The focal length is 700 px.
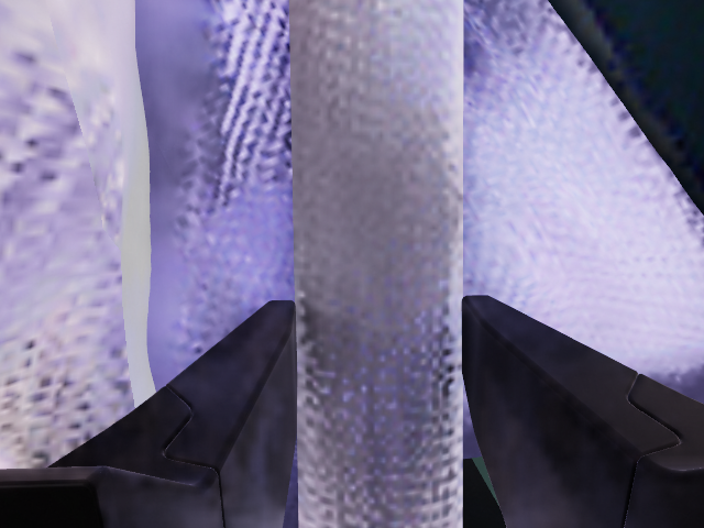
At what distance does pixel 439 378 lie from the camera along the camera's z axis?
106 millimetres

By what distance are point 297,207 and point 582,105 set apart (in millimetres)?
50

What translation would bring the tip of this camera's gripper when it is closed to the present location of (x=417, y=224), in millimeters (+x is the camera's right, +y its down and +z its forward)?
(7, -16, -9)

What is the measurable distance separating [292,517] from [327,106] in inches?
3.00

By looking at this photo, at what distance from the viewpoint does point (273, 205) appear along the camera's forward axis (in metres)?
0.115

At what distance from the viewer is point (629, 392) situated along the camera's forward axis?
0.073m

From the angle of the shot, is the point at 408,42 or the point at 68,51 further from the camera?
the point at 408,42

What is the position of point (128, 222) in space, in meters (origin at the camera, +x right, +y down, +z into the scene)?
(-0.031, -0.006, 0.098)

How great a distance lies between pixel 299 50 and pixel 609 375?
0.204ft

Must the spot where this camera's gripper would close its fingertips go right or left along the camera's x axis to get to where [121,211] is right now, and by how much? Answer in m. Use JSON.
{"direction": "left", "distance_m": 0.034}

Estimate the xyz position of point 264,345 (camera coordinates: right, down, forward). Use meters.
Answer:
(-0.011, 0.010, 0.087)

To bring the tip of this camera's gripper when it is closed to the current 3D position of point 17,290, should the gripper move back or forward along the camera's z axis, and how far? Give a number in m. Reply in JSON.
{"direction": "back", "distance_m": 0.035}

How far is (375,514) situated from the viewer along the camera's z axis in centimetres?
10.5

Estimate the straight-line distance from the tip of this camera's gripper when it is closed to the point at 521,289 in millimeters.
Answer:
25

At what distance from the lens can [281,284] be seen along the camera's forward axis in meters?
0.116

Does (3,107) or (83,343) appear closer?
(3,107)

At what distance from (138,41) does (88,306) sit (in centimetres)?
4.8

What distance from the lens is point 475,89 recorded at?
111mm

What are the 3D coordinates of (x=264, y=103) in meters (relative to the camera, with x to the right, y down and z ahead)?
(-0.014, -0.026, 0.113)

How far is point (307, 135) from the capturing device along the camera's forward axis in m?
0.104

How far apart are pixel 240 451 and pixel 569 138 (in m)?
0.078

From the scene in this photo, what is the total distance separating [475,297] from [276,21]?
0.053m

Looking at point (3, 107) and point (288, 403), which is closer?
point (3, 107)

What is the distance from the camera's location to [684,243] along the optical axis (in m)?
0.120

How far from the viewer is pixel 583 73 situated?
117 millimetres
